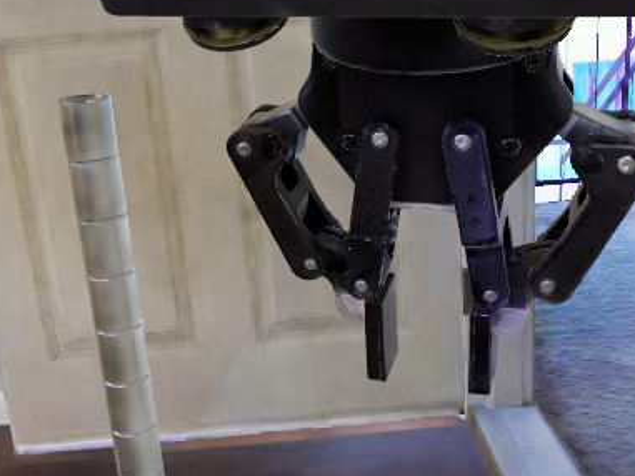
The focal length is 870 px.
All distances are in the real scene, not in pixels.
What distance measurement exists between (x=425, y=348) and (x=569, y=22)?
5.085 feet

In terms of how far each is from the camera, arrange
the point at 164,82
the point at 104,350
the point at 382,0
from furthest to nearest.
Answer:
the point at 164,82, the point at 104,350, the point at 382,0

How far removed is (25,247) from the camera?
1.582m

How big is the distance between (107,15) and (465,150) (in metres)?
1.319

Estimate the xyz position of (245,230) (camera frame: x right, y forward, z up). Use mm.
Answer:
(-133, 1602, 14)

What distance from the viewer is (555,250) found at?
10.87 inches

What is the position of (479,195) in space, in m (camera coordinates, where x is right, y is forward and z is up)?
(0.049, 0.269, 0.013)

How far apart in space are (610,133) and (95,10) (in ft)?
4.390

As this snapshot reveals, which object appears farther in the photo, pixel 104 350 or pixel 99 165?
pixel 104 350

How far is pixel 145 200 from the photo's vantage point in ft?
5.150

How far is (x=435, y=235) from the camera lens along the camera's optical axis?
162.9 cm

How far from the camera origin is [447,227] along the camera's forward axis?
1.625m

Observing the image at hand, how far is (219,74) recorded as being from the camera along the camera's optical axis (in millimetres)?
1512

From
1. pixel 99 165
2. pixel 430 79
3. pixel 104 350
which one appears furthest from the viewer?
pixel 104 350

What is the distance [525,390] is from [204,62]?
92.7 centimetres

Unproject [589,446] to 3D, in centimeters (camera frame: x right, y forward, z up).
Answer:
(54.5, 176.2, -42.1)

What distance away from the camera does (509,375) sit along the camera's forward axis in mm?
1779

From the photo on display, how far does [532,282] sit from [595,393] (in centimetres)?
180.3

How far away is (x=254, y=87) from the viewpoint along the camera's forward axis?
1.524 metres

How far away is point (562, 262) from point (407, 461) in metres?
1.473

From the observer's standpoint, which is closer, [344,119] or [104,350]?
[344,119]

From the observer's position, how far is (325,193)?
5.213ft
